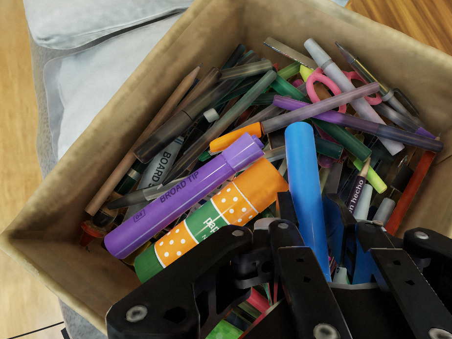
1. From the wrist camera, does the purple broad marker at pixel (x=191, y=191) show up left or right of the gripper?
To center on the purple broad marker at pixel (x=191, y=191), the arm must translate left.
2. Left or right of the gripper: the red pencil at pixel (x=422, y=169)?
With respect to the fingers, the red pencil at pixel (x=422, y=169) is located on the right.
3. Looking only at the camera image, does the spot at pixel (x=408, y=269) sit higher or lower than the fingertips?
In the camera image, the spot at pixel (x=408, y=269) appears lower than the fingertips.
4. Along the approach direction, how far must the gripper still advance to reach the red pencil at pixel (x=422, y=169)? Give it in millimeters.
Only counting the approach direction, the red pencil at pixel (x=422, y=169) is forward of the fingertip plane by 57 millimeters.
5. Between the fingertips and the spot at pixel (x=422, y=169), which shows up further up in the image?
In the image, the spot at pixel (x=422, y=169) appears further up.
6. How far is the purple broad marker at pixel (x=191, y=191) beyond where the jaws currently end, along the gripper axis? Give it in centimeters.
The forward distance from the fingertips along the gripper's pointing direction to the purple broad marker at pixel (x=191, y=191) is 2 centimeters.
